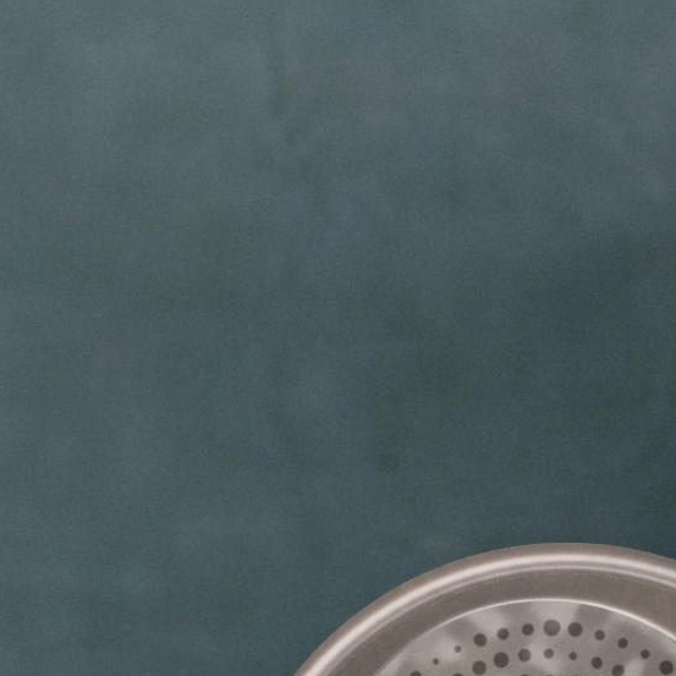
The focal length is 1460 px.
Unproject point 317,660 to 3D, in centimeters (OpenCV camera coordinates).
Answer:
(-0.1, 2.4, 10.8)

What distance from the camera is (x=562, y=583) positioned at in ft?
0.40

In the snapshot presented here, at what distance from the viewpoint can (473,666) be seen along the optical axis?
0.401 feet

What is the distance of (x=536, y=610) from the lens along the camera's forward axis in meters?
0.12

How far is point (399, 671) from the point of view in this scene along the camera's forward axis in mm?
122

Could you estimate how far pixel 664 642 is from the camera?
122mm

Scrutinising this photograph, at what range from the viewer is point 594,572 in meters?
0.11

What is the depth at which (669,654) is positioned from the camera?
122 mm

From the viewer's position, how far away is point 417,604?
0.11 m

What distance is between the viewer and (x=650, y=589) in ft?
0.39
